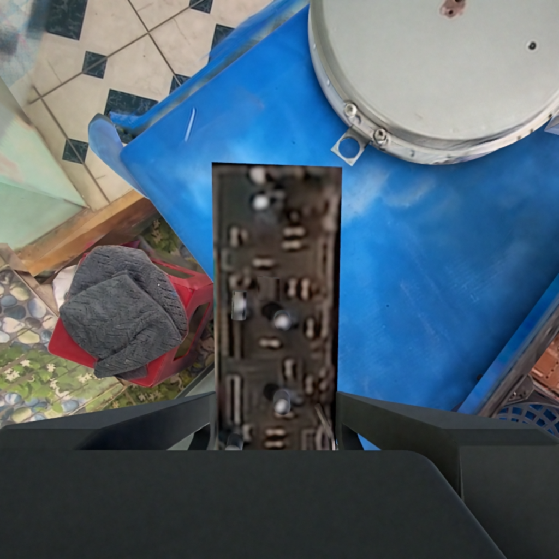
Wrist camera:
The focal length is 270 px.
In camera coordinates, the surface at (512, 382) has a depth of 179 mm.
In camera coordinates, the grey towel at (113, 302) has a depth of 530 mm.
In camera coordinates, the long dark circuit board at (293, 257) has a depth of 106 mm.
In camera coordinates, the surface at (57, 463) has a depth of 37 mm.
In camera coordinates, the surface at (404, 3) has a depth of 173 mm.
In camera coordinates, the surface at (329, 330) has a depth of 108 mm.
